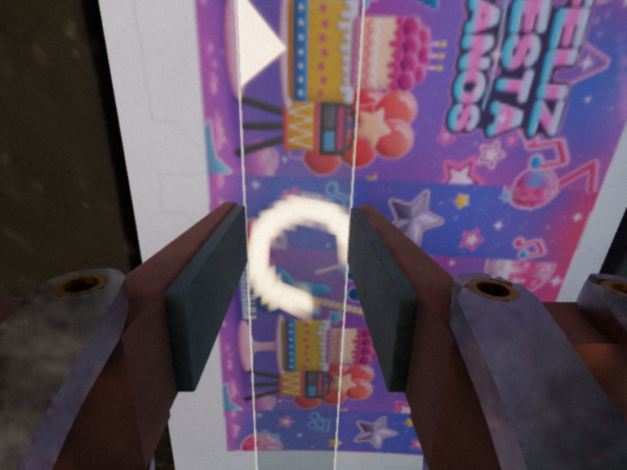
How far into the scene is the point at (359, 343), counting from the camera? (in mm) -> 181 mm
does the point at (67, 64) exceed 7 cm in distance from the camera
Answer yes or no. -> yes
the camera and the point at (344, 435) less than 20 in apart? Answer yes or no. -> yes
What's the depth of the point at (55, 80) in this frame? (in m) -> 0.136 m
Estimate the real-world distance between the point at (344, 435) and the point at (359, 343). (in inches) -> 2.9 in
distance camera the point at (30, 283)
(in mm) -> 172 mm
